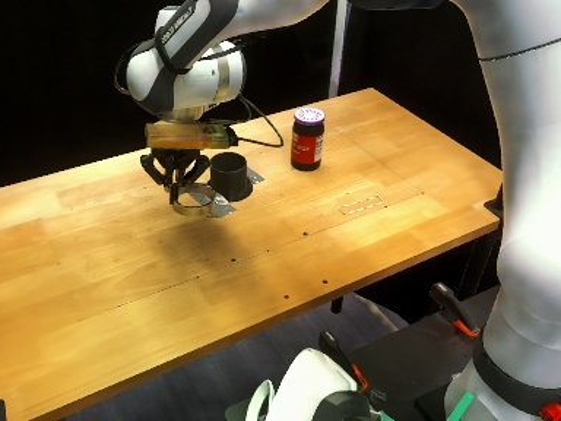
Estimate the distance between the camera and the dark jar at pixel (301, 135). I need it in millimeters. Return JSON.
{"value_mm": 1209}
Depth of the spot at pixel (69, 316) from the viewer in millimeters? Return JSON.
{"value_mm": 913}
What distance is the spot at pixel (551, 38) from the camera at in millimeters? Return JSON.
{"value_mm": 471}
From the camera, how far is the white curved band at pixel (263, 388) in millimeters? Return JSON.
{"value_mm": 805}
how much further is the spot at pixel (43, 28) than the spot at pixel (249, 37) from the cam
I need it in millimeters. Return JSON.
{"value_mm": 555}
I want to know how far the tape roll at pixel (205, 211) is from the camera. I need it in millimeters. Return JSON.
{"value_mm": 1035}
